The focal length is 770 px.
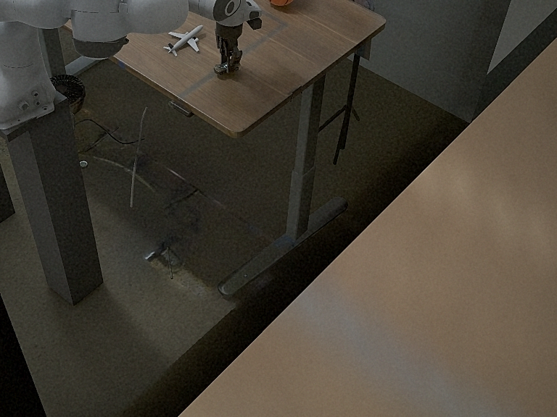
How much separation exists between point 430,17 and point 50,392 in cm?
214.0

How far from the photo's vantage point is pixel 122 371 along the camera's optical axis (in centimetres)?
255.5

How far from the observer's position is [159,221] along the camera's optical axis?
2.992 m

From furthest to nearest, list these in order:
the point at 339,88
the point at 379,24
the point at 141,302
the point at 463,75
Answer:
the point at 339,88
the point at 463,75
the point at 141,302
the point at 379,24

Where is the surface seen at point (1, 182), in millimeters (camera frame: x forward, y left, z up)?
(2826, 1024, 98)

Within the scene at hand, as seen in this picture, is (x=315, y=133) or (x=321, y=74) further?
(x=315, y=133)

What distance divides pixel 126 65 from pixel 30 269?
967mm

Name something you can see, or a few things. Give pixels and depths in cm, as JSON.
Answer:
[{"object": "toy airplane", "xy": [188, 36], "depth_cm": 232.4}]

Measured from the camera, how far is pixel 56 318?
2676mm

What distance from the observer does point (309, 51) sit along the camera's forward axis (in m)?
2.346

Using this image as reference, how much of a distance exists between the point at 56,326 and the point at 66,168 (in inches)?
26.06

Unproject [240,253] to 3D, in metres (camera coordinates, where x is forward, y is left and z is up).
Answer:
(2.911, 0.145, -0.172)

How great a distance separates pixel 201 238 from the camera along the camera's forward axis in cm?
294.9

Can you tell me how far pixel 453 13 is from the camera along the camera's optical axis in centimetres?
319.5

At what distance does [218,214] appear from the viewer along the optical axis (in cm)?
303.3

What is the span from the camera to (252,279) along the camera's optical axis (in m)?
2.801

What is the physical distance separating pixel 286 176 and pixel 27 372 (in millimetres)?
1633

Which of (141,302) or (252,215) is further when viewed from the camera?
(252,215)
